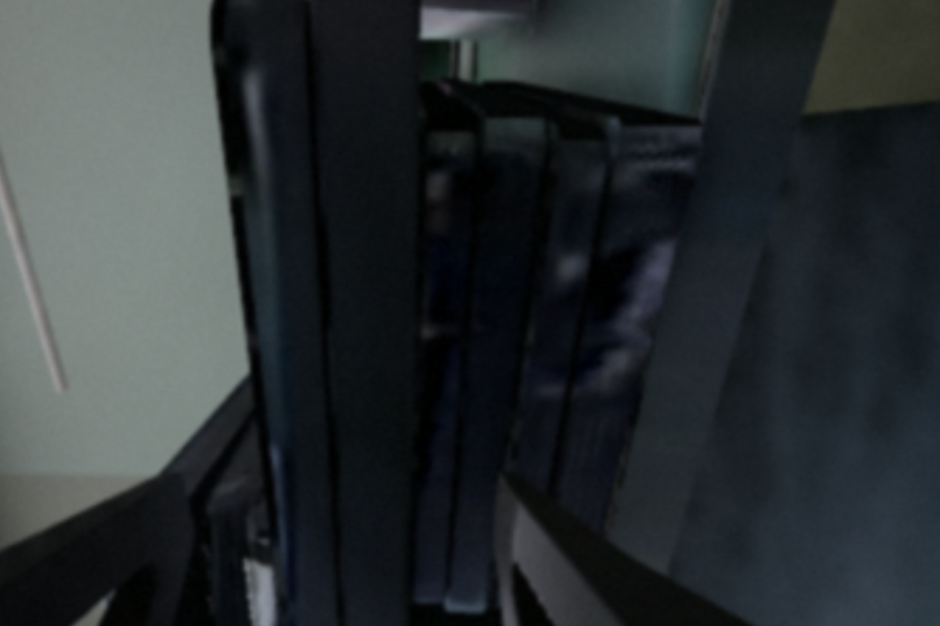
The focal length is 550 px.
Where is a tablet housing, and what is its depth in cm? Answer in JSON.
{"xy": [338, 108], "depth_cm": 7.3}
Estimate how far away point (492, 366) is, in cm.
13.9
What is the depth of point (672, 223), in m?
0.120
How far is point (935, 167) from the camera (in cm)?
20.9
